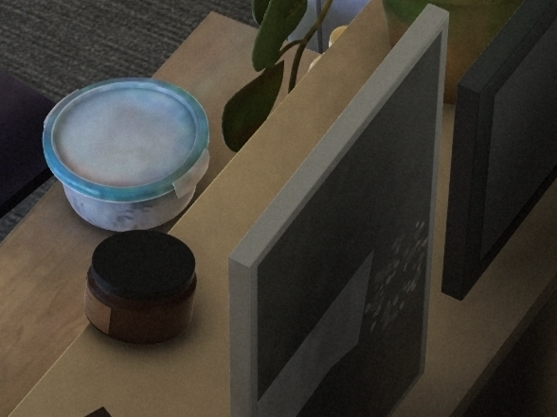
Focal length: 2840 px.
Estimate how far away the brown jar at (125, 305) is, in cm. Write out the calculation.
Actual span ≈ 7.4 cm
Endpoints: (83, 303), (193, 309)
Apparent span = sqrt((193 - 83)^2 + (309 - 303)^2) = 110 px
Depth = focal length * actual span / apparent span = 2840 * 7.4 / 110 = 191.1 cm
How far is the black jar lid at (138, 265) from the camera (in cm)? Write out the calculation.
Actual span ≈ 6.8 cm
Endpoints: (90, 265), (194, 265)
Apparent span = 194 - 90 = 104 px
Depth = focal length * actual span / apparent span = 2840 * 6.8 / 104 = 185.7 cm
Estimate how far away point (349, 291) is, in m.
1.628
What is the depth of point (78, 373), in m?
1.835
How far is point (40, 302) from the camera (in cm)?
288.8
